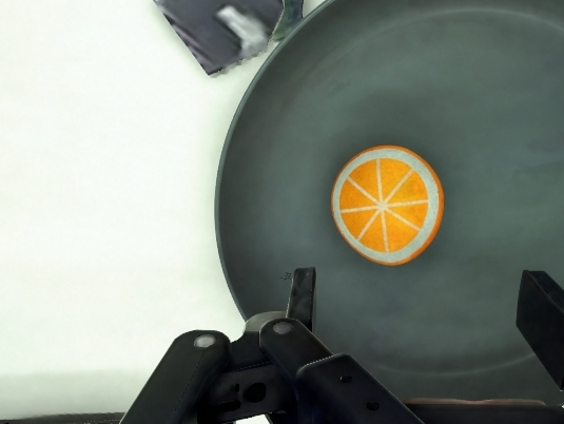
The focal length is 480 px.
<question>Tell me how far into the scene the orange seen at (381, 203) sits, measured from the camera.
A) 0.33 metres
B) 0.22 metres</question>
<answer>B</answer>
<question>Distance of the point at (231, 26) from the lens?
A) 0.24 metres
B) 0.34 metres
C) 0.48 metres</question>
<answer>A</answer>
<question>I want to know how far the point at (507, 274) is from the camera.
A) 0.54 metres
B) 0.27 metres</question>
<answer>B</answer>
<question>How far is the point at (324, 252) from where the picture was taken?
A) 0.27 metres
B) 0.70 metres
C) 0.17 metres
D) 0.44 metres</question>
<answer>A</answer>
<question>Is the point at (287, 292) set back farther from the camera than the point at (372, 151)?
A) No
B) Yes</question>
<answer>B</answer>
<question>Tell me the distance from the viewpoint to the point at (147, 211).
A) 0.28 metres
B) 0.08 metres
C) 0.04 metres
D) 0.15 metres</question>
<answer>A</answer>
<question>Quick one: depth of the point at (218, 32)?
A) 0.06 metres
B) 0.03 metres
C) 0.12 metres
D) 0.24 metres</question>
<answer>D</answer>
<question>What's the length of the vector from the point at (147, 211) to the orange seen at (381, 203)?
A) 0.14 metres
B) 0.06 metres
C) 0.22 metres
D) 0.09 metres</question>
<answer>A</answer>
